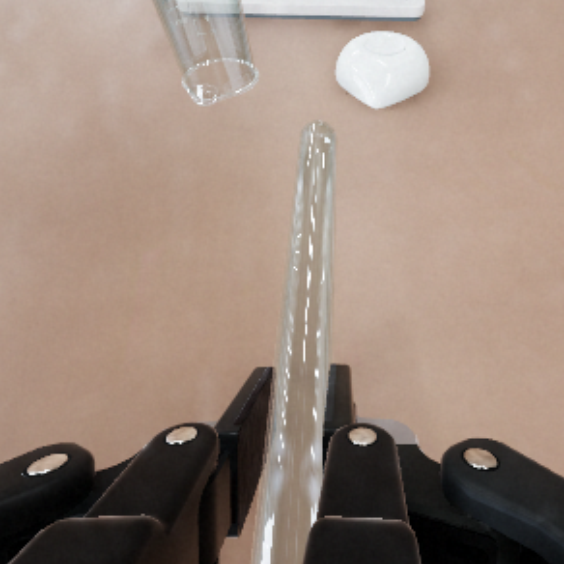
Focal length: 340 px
### What distance separates the small white bowl near (367, 60) from point (51, 176)?
about 8.0 inches

### Which of these is closer to the viewer: point (273, 236) or the small white bowl near (367, 60)?
point (273, 236)

### How do point (259, 393) and point (391, 257) compare, which is closer to the camera?
point (259, 393)

### How far do you reckon point (286, 4) is from point (491, 134)?
about 8.2 inches

### Need to know the nearer one: point (51, 176) or point (286, 4).
point (51, 176)

### how far apart point (391, 257) and point (557, 331)
about 3.1 inches

### Would you say point (557, 331) sits under 7 inches away from the camera? Write 1 for yes and 0 for no.
1

### Quick one: depth of point (491, 134)?
about 7.2 inches

